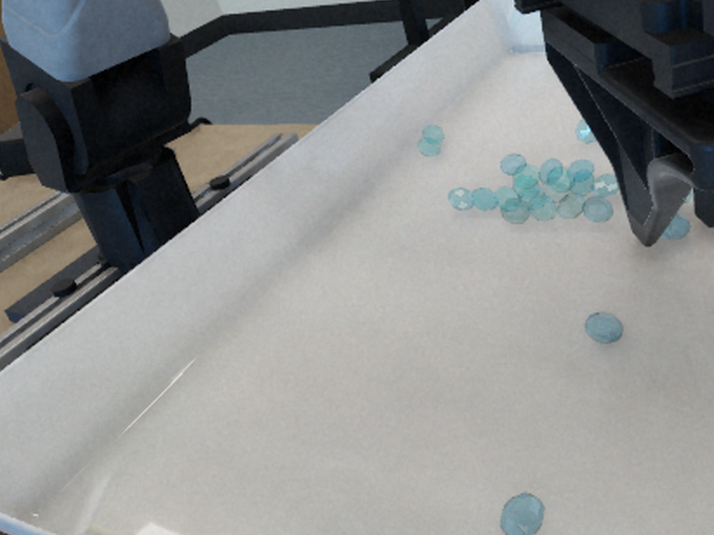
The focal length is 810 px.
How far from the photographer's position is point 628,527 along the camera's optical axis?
0.17 meters

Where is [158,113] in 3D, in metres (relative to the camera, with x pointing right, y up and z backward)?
(-0.106, 0.083, -0.446)

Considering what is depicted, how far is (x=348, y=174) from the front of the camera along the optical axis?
0.35 m

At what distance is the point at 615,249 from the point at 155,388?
0.16 metres

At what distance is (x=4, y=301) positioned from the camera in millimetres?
553

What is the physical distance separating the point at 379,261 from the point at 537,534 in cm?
14.0

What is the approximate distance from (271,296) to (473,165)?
11.0 cm

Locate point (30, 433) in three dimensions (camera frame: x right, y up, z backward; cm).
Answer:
(-9.2, -4.7, -23.8)

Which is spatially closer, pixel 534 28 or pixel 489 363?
pixel 489 363

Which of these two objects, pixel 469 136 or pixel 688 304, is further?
pixel 469 136

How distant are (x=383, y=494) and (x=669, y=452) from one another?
7.1 cm

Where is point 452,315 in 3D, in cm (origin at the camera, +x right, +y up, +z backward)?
(3.1, -1.5, -25.9)

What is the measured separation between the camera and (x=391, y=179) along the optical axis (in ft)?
1.18

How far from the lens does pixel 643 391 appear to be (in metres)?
0.21

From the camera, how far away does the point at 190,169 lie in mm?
677

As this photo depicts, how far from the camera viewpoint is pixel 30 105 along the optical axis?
16.57 inches

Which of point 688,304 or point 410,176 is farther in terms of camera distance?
point 410,176

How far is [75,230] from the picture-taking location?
0.63 metres

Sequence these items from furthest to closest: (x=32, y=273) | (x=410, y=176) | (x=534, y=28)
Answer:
(x=32, y=273) > (x=534, y=28) > (x=410, y=176)

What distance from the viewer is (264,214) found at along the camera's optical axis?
1.024 feet

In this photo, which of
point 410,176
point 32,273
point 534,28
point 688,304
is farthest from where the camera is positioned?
point 32,273

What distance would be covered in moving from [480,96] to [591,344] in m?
0.22

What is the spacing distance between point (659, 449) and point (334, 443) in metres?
0.09
